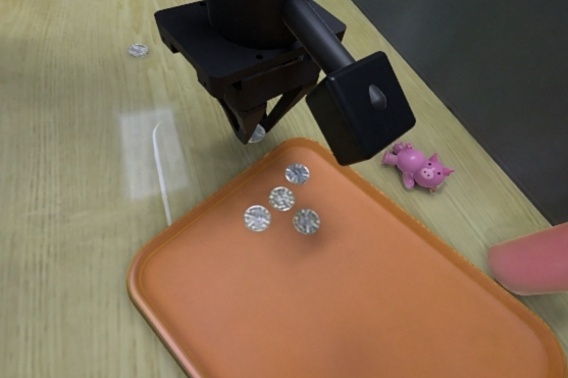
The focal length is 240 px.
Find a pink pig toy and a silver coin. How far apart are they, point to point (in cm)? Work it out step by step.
Pink pig toy: at (430, 172), depth ~ 23.7 cm
Silver coin: at (253, 222), depth ~ 21.3 cm
Gap across the image ~ 18.1 cm
Depth gap = 23.7 - 21.3 = 2.4 cm
Straight-line distance = sqrt(gap across the image**2 + depth gap**2) = sqrt(18.1**2 + 2.4**2) = 18.3 cm
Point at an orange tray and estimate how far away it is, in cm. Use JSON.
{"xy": [375, 354], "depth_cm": 17.9}
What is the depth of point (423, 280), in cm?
21.0
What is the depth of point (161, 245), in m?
0.19
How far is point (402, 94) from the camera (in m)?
0.12
